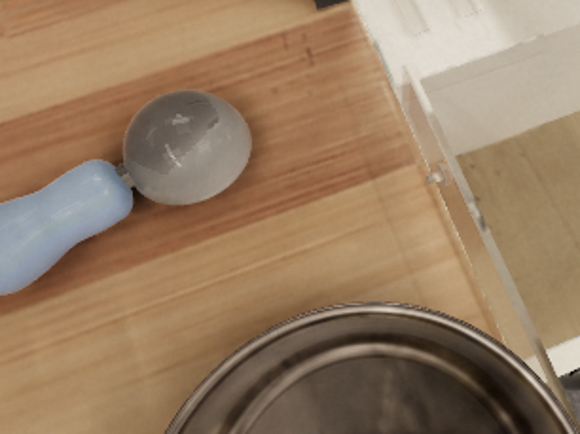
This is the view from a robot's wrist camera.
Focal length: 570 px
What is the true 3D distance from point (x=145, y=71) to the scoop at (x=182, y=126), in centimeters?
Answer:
About 4.5 centimeters, straight-line.
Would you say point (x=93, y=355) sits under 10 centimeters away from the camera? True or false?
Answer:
False
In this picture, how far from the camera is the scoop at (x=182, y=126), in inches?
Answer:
Around 6.3 inches.
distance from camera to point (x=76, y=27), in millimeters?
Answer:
204 millimeters or so.
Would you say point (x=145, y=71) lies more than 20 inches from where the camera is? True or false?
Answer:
False
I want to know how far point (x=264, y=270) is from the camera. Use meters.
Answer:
Its depth is about 0.168 meters.
